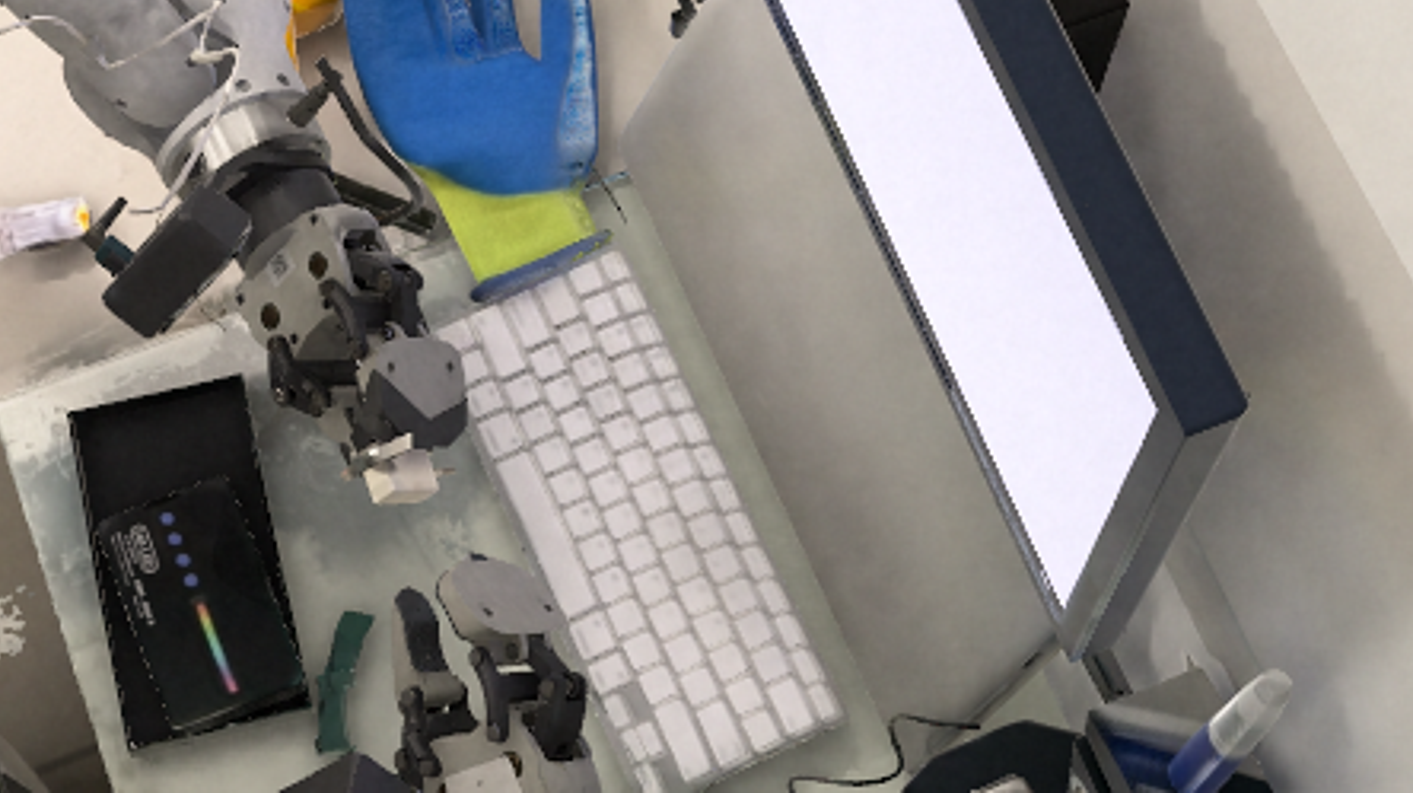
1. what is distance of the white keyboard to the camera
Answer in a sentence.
The white keyboard lies at roughly 1.68 meters from the camera.
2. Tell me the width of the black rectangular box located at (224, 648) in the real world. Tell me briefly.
The black rectangular box located at (224, 648) measures 0.07 meters across.
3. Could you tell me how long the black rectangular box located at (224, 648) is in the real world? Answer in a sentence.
The real-world length of the black rectangular box located at (224, 648) comes to approximately 0.12 meters.
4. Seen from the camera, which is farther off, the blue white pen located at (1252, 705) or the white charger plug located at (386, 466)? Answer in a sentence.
Comparing the white charger plug located at (386, 466) and the blue white pen located at (1252, 705), the more distant object is the white charger plug.
